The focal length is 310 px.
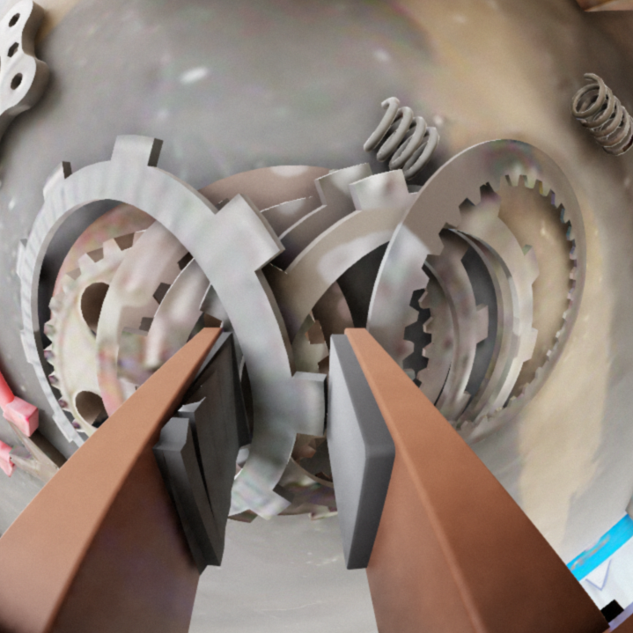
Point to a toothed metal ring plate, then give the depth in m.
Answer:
[401, 259], 0.069 m

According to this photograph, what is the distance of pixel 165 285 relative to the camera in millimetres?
67

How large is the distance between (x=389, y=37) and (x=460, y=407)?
13.3cm

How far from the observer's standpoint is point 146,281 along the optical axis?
0.06 meters

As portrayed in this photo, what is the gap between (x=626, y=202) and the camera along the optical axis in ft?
0.30

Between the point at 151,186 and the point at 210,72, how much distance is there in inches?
1.78

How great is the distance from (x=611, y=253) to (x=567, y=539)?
0.42 m

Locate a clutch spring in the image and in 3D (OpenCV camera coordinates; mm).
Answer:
[414,159], at (28, -46, 80)

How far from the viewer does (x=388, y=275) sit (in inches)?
2.73

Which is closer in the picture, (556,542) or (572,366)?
(572,366)

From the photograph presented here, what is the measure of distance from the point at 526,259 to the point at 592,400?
0.13m

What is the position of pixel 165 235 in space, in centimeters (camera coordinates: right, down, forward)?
(-3.3, -1.8, 6.1)

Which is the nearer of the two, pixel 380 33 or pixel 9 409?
pixel 380 33

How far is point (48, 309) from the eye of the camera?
0.09m

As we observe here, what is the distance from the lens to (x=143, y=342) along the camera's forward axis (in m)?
0.06

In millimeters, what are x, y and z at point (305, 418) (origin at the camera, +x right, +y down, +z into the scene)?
(-2, 20, 60)

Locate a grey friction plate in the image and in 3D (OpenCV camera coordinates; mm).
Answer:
(252,303), at (-12, -2, 56)

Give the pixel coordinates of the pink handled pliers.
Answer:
[15,412]

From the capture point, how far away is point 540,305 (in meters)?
0.10

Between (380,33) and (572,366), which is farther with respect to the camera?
(572,366)

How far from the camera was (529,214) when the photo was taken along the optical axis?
91mm
